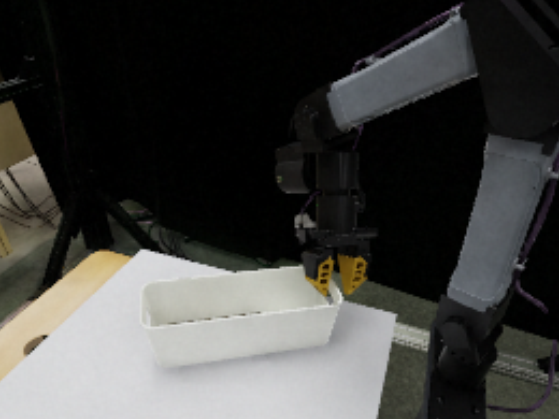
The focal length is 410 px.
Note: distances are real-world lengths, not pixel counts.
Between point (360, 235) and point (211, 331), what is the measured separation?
0.24m

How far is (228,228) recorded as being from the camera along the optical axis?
1.74 metres

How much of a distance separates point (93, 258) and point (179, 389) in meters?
0.39

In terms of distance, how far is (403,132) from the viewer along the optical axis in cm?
130.7

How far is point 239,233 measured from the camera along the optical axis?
1.72 metres

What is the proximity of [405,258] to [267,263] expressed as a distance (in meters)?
0.58

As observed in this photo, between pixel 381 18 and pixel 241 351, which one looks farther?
pixel 381 18

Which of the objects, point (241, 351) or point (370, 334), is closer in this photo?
point (241, 351)

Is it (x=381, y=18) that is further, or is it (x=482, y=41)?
(x=381, y=18)

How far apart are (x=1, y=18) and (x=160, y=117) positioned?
0.50 meters

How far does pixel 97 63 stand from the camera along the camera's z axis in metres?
1.59

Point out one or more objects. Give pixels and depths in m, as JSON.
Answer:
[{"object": "long white plastic bin", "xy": [280, 289], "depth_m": 0.639}]

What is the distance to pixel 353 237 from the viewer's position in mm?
567

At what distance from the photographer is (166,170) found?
5.586ft

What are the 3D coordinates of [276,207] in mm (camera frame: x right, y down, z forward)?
(-15, 21, 1592)

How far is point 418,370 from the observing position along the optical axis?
1.32 m

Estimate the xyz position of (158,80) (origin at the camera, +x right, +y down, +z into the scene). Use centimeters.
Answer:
(-40.8, -39.6, 148.6)

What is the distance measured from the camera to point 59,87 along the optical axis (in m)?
1.42
